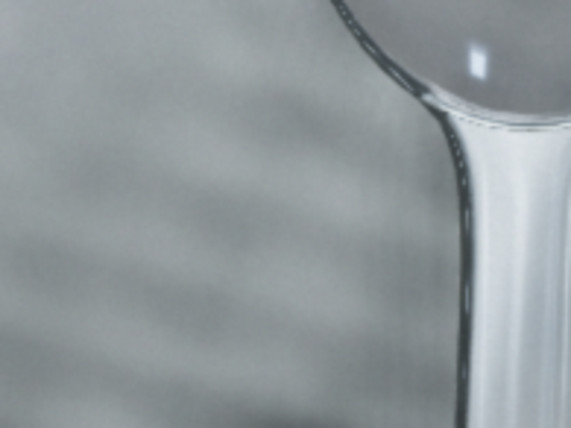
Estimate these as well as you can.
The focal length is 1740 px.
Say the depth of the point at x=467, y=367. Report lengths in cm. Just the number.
11.6
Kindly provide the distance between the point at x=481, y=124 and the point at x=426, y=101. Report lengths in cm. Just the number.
0.4
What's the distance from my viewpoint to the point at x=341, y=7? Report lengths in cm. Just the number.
10.4
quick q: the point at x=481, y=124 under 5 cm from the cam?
No
